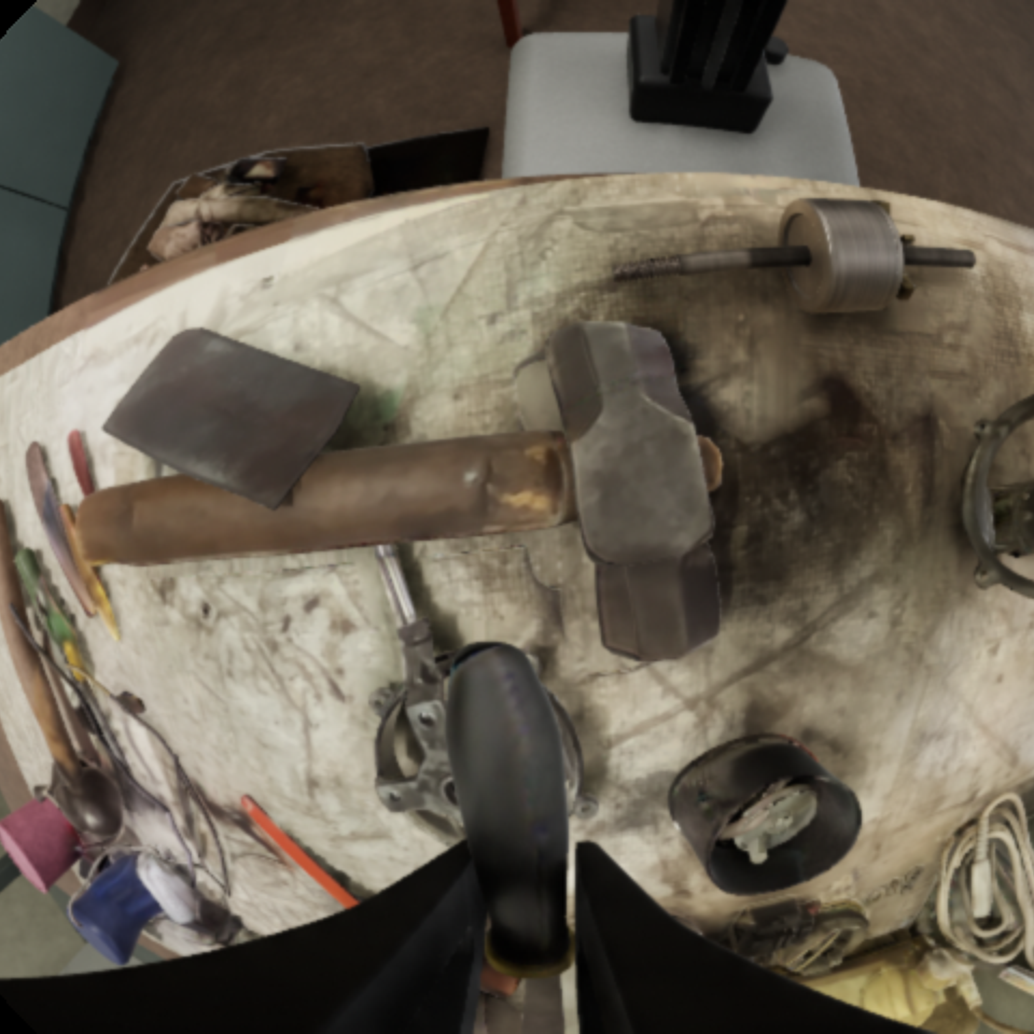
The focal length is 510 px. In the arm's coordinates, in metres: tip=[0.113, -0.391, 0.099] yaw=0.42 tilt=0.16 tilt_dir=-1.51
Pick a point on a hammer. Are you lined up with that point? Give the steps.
Hammer: pixel (643, 565)
Where the gripper would land: (565, 610)
Error right in the picture ≈ 0.025 m
Error up in the picture ≈ 0.027 m
Picture right, in the arm's axes = (cos(yaw), sin(yaw)) = (cos(0.42), sin(0.42)) = (0.913, 0.408)
Picture up, in the arm's axes = (-sin(yaw), cos(yaw)) = (-0.408, 0.913)
Move = error right × picture right + error up × picture up = 0.025 × (0.913, 0.408) + 0.027 × (-0.408, 0.913) = (0.012, 0.035) m
Target = tip + move = (0.113, -0.391) + (0.012, 0.035) = (0.125, -0.356) m
Length of the move = √(0.012² + 0.035²) = 0.037 m
Lined up (within 0.02 m)? 0.037 ≥ 0.02, so no
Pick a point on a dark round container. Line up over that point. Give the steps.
Dark round container: pixel (714, 778)
Where the gripper would land: (565, 610)
Error right in the picture ≈ 0.061 m
Error up in the picture ≈ -0.065 m
Picture right, in the arm's axes = (cos(yaw), sin(yaw)) = (cos(0.42), sin(0.42)) = (0.913, 0.408)
Picture up, in the arm's axes = (-sin(yaw), cos(yaw)) = (-0.408, 0.913)
Move = error right × picture right + error up × picture up = 0.061 × (0.913, 0.408) + (-0.065) × (-0.408, 0.913) = (0.082, -0.034) m
Target = tip + move = (0.113, -0.391) + (0.082, -0.034) = (0.195, -0.425) m
Length of the move = √(0.082² + (-0.034)²) = 0.089 m
Lined up before moving (within 0.02 m)? 0.089 ≥ 0.02, so no
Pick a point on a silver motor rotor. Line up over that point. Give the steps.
Silver motor rotor: pixel (851, 246)
Where the gripper would land: (565, 610)
Error right in the picture ≈ 0.093 m
Error up in the picture ≈ 0.130 m
Picture right, in the arm's axes = (cos(yaw), sin(yaw)) = (cos(0.42), sin(0.42)) = (0.913, 0.408)
Picture up, in the arm's axes = (-sin(yaw), cos(yaw)) = (-0.408, 0.913)
Move = error right × picture right + error up × picture up = 0.093 × (0.913, 0.408) + 0.130 × (-0.408, 0.913) = (0.032, 0.157) m
Target = tip + move = (0.113, -0.391) + (0.032, 0.157) = (0.145, -0.234) m
Length of the move = √(0.032² + 0.157²) = 0.160 m
Lined up before moving (within 0.02 m)? 0.160 ≥ 0.02, so no
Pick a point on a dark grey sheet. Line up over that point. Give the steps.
Dark grey sheet: pixel (220, 427)
Where the gripper would land: (565, 610)
Error right in the picture ≈ -0.131 m
Error up in the picture ≈ 0.074 m
Picture right, in the arm's axes = (cos(yaw), sin(yaw)) = (cos(0.42), sin(0.42)) = (0.913, 0.408)
Picture up, in the arm's axes = (-sin(yaw), cos(yaw)) = (-0.408, 0.913)
Move = error right × picture right + error up × picture up = -0.131 × (0.913, 0.408) + 0.074 × (-0.408, 0.913) = (-0.150, 0.014) m
Target = tip + move = (0.113, -0.391) + (-0.150, 0.014) = (-0.037, -0.377) m
Length of the move = √((-0.150)² + 0.014²) = 0.151 m
Lined up before moving (within 0.02 m)? 0.151 ≥ 0.02, so no
